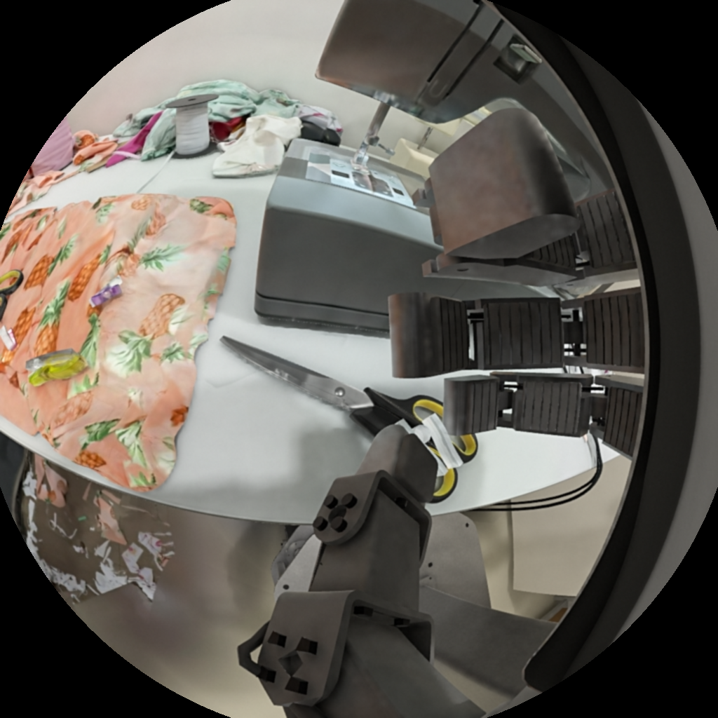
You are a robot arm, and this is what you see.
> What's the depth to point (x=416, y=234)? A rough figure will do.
From the look of it, point (x=416, y=234) is 0.15 meters from the camera.
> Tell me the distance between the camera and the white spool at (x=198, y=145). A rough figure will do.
The camera sees the white spool at (x=198, y=145) at a depth of 0.29 meters.
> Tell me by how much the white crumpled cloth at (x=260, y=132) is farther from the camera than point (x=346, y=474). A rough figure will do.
In this image, the white crumpled cloth at (x=260, y=132) is behind point (x=346, y=474) by roughly 0.12 meters.
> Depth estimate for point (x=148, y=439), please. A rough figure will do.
The depth of point (x=148, y=439) is 0.12 meters.
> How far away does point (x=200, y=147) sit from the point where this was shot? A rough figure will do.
Point (x=200, y=147) lies at roughly 0.29 meters from the camera.
